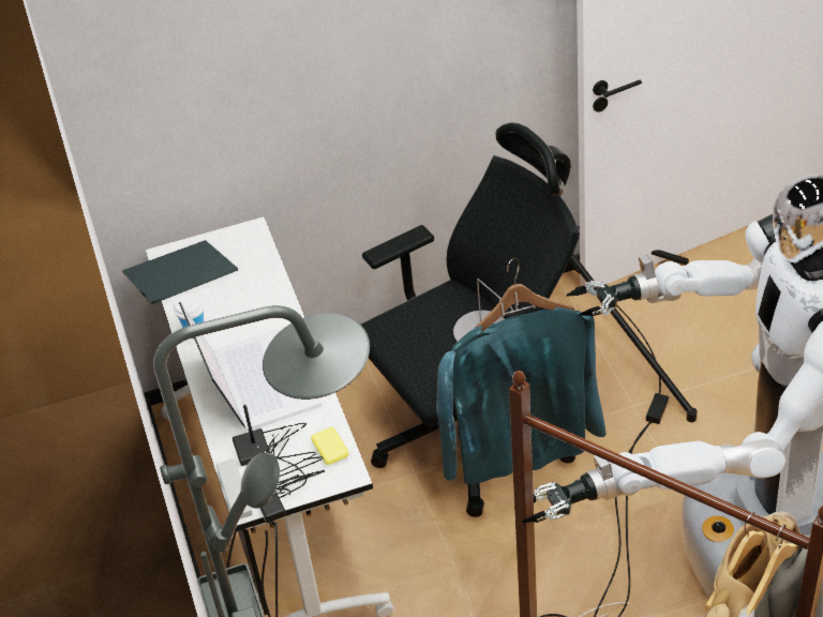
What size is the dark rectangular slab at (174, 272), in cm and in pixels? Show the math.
Real size ≈ 29.6 cm
Opposite edges: (136, 287), (223, 255)
Apparent size = √((223 − 136)² + (287 − 255)²) = 93 px
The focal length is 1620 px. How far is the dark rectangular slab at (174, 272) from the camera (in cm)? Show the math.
Depth = focal length × real size / apparent size = 1620 × 29.6 / 93 = 515.6 cm
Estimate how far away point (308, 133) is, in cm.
524.4
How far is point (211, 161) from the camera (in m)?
5.18
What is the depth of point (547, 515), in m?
4.03
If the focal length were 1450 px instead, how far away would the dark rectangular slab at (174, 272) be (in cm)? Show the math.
Depth = focal length × real size / apparent size = 1450 × 29.6 / 93 = 461.5 cm
